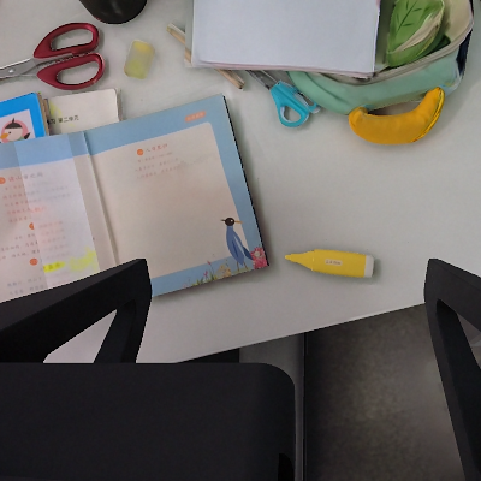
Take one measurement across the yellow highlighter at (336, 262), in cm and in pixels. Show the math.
True size: about 10.1 cm
Edges: (285, 257), (373, 266)
Apparent size = sqrt((373 - 285)^2 + (266 - 257)^2) = 88 px
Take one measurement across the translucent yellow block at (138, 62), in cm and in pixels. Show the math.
True size: about 4.4 cm
Edges: (133, 78), (145, 42)
Apparent size = sqrt((145 - 133)^2 + (78 - 42)^2) = 38 px
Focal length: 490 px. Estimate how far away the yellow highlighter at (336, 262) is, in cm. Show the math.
Depth = focal length * true size / apparent size = 490 * 10.1 / 88 = 56.2 cm
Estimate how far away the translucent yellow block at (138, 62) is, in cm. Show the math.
Depth = focal length * true size / apparent size = 490 * 4.4 / 38 = 56.7 cm
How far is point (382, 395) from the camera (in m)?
1.237
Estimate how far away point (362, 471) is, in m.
1.225
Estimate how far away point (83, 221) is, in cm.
55.3
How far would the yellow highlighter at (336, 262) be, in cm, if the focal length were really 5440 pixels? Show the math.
Depth = focal length * true size / apparent size = 5440 * 10.1 / 88 = 624.4 cm
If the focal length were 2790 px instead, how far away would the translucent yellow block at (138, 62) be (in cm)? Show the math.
Depth = focal length * true size / apparent size = 2790 * 4.4 / 38 = 323.1 cm
